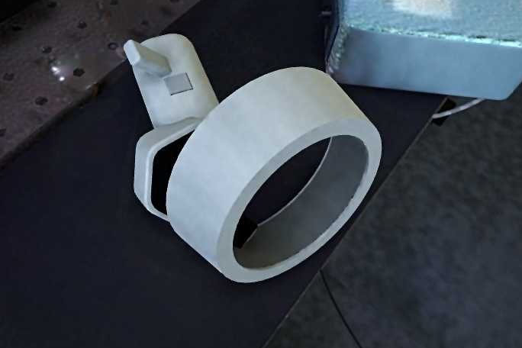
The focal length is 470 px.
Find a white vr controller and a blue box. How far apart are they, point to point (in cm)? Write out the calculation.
White vr controller: pixel (198, 136), depth ≈ 16.0 cm
Blue box: pixel (451, 6), depth ≈ 25.2 cm
Gap in the image plane ≈ 15.0 cm
Depth gap = 25.2 - 16.0 = 9.2 cm
Distance = √(gap in the image plane² + depth gap²) = √(15.0² + 9.2²) = 17.6 cm
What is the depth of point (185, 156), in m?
0.16
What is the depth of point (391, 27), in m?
0.24
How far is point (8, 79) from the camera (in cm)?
24.9
